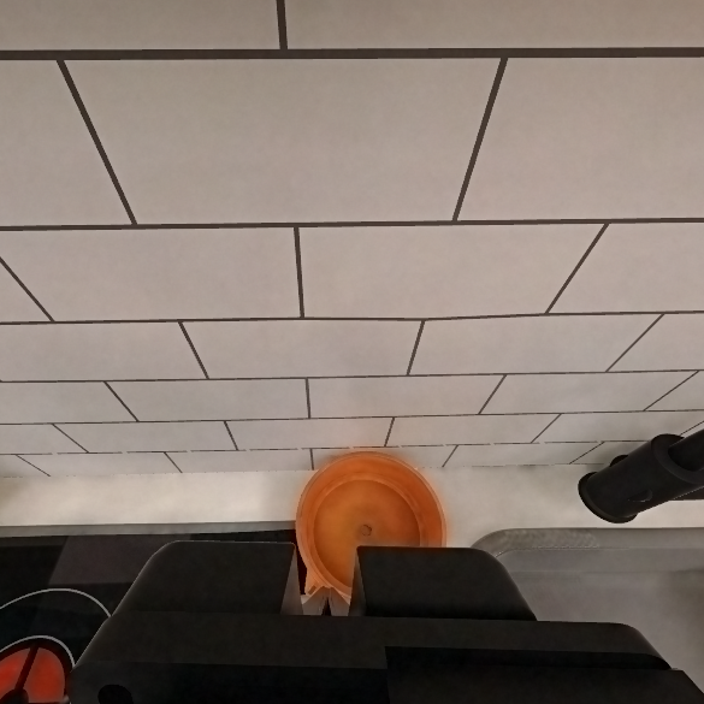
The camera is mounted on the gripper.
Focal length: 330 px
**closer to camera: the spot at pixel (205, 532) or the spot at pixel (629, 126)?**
spot at pixel (629, 126)

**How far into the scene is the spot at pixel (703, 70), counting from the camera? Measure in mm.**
93

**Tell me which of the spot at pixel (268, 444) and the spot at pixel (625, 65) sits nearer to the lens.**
spot at pixel (625, 65)

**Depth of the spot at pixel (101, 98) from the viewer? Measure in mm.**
81

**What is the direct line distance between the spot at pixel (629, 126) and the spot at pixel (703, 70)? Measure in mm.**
14

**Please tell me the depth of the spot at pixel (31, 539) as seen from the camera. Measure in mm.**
179

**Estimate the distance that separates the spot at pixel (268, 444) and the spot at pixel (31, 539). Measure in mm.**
167

